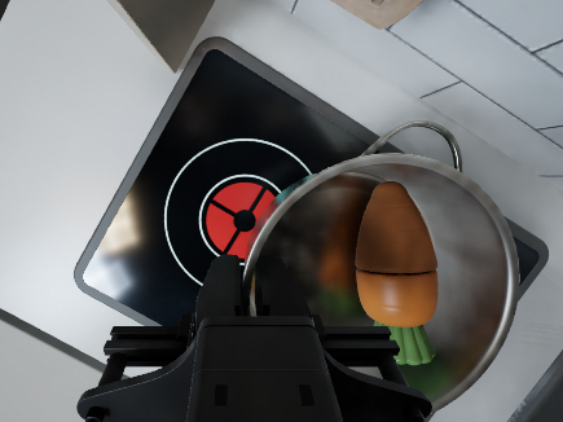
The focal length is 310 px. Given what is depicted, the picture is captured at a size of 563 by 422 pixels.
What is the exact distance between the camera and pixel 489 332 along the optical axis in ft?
0.51

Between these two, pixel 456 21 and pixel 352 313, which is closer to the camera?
pixel 456 21

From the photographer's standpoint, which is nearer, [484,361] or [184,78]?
[484,361]

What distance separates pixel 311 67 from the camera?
0.659 feet

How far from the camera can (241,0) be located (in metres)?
0.19

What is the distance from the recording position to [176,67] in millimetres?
183

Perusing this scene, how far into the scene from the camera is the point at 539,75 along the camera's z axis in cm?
15.2

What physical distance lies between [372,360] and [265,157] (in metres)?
0.13

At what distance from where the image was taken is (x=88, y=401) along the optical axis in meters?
0.08

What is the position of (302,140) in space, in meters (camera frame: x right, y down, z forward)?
(0.011, -0.046, 0.202)

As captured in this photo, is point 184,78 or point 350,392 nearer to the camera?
point 350,392

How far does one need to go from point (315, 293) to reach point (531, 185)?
16.9 cm

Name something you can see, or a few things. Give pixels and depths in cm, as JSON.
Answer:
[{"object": "toy carrot", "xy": [407, 234], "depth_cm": 15.4}]

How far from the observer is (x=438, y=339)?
0.569 ft

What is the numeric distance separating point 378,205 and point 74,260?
0.641ft

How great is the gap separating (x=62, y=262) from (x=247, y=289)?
0.497ft

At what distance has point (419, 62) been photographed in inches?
7.13

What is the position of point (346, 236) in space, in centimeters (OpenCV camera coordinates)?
(3.5, 1.5, 18.4)
